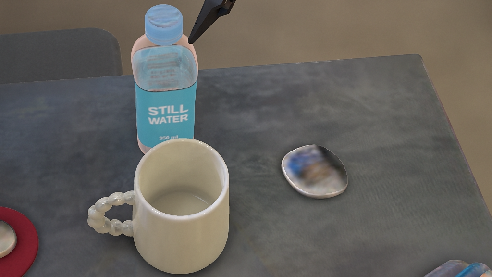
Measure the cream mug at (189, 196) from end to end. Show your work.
Actual span ≈ 11.2 cm
Endpoints: (136, 248), (225, 163)
Apparent span = √((225 - 136)² + (248 - 163)²) = 123 px
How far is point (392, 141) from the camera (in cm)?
75.3
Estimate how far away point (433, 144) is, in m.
0.755
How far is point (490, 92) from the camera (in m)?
1.842
